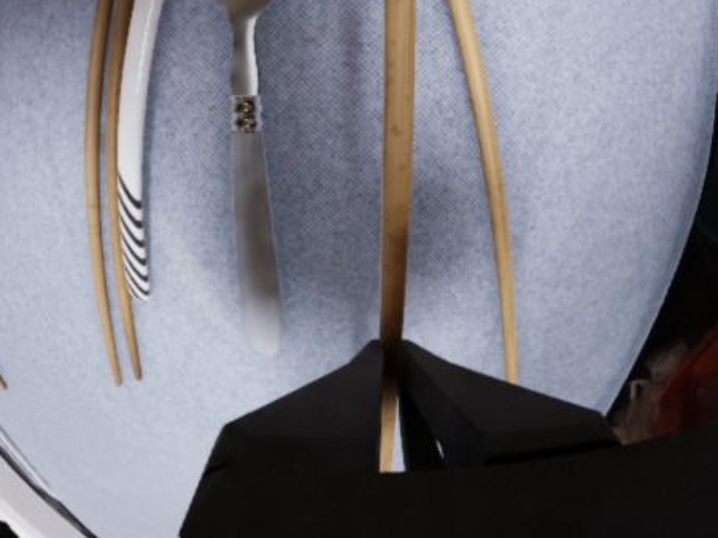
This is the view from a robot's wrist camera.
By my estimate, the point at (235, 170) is 12.4 centimetres from the camera.
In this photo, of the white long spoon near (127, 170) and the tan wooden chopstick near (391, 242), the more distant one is the white long spoon.
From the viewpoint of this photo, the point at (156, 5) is 9.4 centimetres away.
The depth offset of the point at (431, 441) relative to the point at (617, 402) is -63.4 centimetres.
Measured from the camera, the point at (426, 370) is 7.4 centimetres away.
